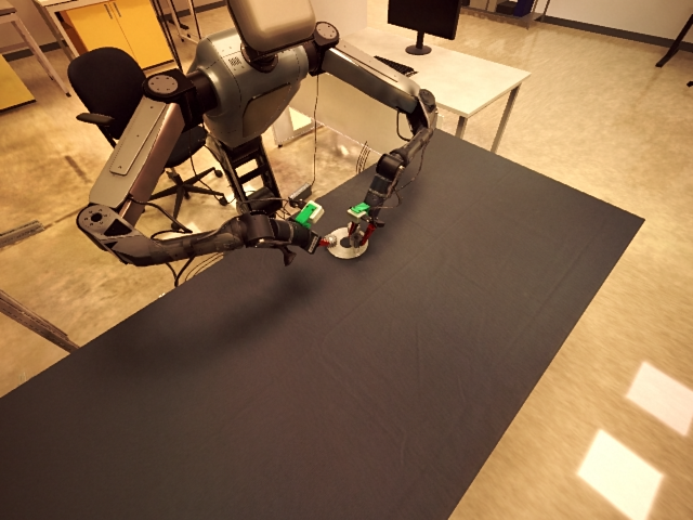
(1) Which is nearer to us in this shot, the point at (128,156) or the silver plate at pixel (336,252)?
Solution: the point at (128,156)
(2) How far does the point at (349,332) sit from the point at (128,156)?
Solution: 63.8 cm
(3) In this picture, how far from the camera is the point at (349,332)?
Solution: 87.0 cm
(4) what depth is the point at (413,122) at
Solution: 104.6 cm
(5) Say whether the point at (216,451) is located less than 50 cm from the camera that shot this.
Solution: no
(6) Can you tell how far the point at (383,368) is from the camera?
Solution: 80.4 cm
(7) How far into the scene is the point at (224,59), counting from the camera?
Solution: 77.9 cm
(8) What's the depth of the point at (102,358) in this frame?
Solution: 84.8 cm
